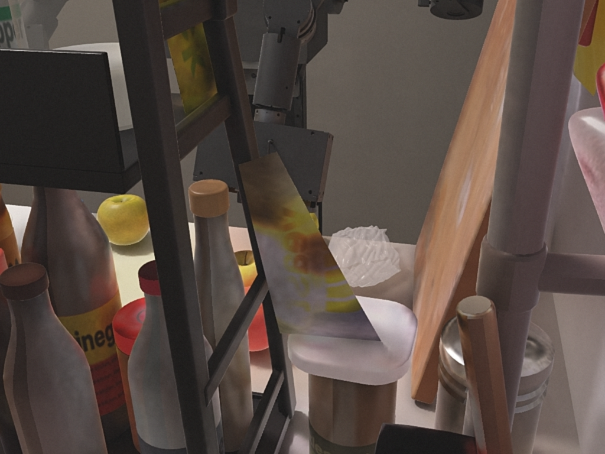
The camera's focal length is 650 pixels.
> Depth estimate for the black spice rack at [48, 103], please.
[1] 322 mm
[2] 167 mm
1
> What depth does the camera see the brown rod at [477, 336] at?
[1] 385 mm
[2] 177 mm
1
> Checking: how far is the spot at [152, 355] from my camera right now?
[1] 440 mm
[2] 250 mm
[3] 775 mm
[4] 1366 mm
1
> What is the depth value of the spot at [385, 10]?
[1] 8901 mm
[2] 1813 mm
[3] 5237 mm
[4] 3081 mm
2
> What's the camera depth reading for the spot at [234, 311]?
[1] 303 mm
[2] 533 mm
2
> what is the distance from camera to the spot at [262, 312] minus the distance to the spot at [305, 314]
[1] 392 mm
[2] 233 mm
2
